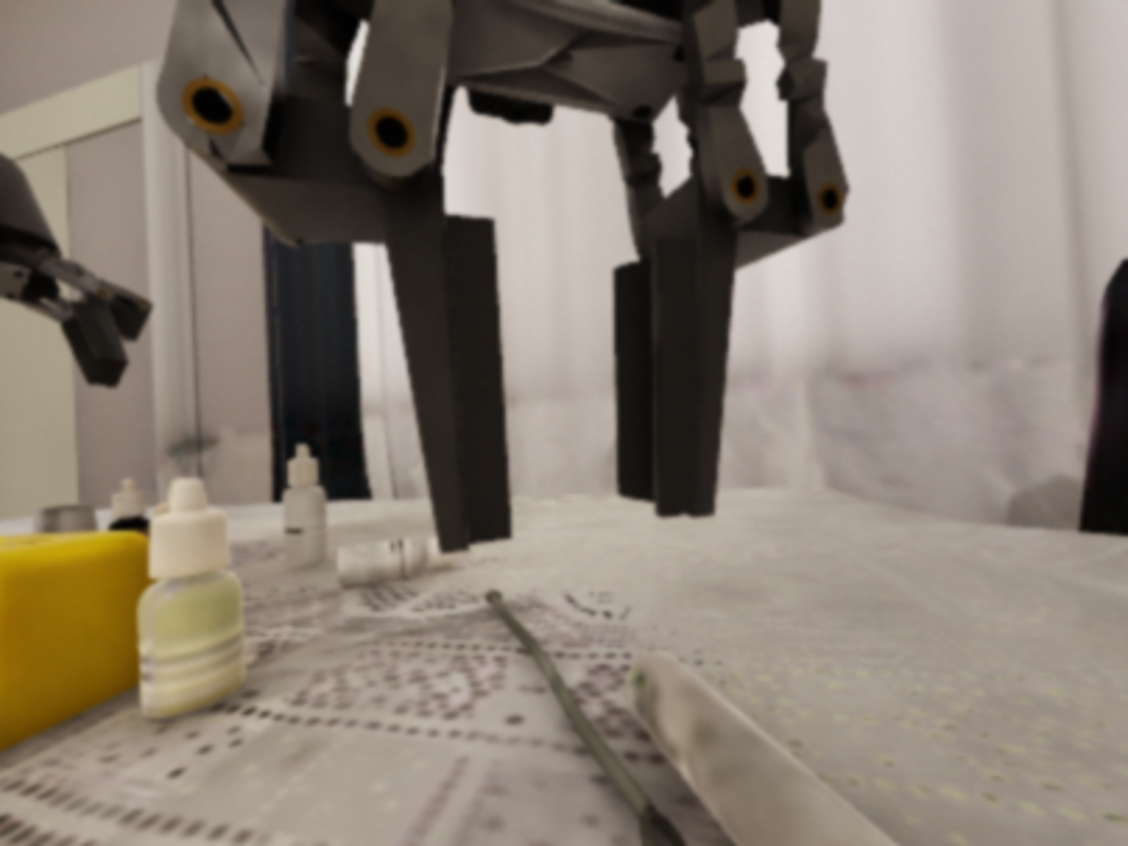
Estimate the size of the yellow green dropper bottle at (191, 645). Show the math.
Actual span ~ 3.8 cm
Opposite edges: (189, 575), (194, 708)
Apparent span = sqrt((194 - 189)**2 + (708 - 575)**2) = 133 px
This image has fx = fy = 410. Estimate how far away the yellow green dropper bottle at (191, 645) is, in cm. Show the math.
Depth = focal length * actual span / apparent span = 410 * 3.8 / 133 = 11.7 cm
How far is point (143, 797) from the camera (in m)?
0.090
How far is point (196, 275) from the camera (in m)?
1.198
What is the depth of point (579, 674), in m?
0.130
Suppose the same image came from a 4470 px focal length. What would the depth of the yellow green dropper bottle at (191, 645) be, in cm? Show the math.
Depth = focal length * actual span / apparent span = 4470 * 3.8 / 133 = 127.7 cm
